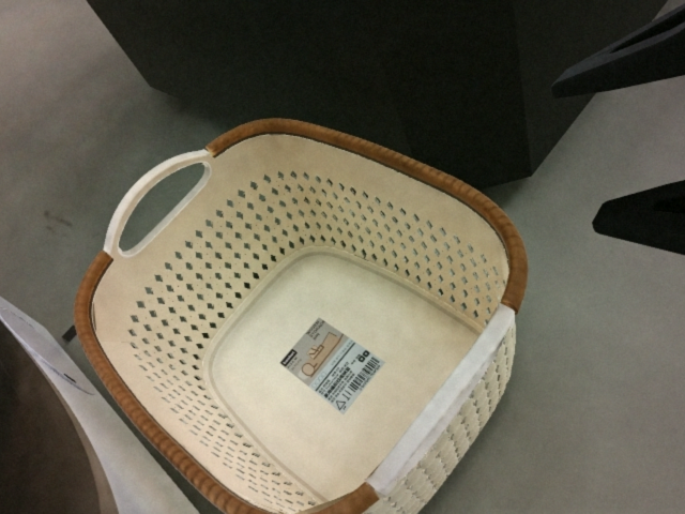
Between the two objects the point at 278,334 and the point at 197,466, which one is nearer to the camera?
the point at 197,466

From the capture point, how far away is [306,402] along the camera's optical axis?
0.468 metres

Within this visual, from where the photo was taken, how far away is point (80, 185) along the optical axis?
0.772 meters

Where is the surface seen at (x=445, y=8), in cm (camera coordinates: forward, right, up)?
(36.1, 6.4, 15.5)

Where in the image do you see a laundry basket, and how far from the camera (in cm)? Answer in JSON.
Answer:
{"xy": [376, 429], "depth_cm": 43.6}

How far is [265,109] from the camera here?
0.582 m

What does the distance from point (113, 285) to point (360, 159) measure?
212 millimetres

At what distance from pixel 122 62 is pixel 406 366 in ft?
2.467

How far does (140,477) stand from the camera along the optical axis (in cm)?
37.4

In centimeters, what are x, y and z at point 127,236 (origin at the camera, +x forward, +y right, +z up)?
(67.8, -25.7, 2.5)

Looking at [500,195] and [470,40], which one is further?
[500,195]

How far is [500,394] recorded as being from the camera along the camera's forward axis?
0.397 metres

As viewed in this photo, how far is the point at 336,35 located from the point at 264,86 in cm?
15.7

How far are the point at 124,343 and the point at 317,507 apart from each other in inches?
8.62

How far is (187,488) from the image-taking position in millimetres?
469

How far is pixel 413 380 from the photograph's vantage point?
448 mm

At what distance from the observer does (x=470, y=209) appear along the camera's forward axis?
353 mm

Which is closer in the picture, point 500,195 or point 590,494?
point 590,494
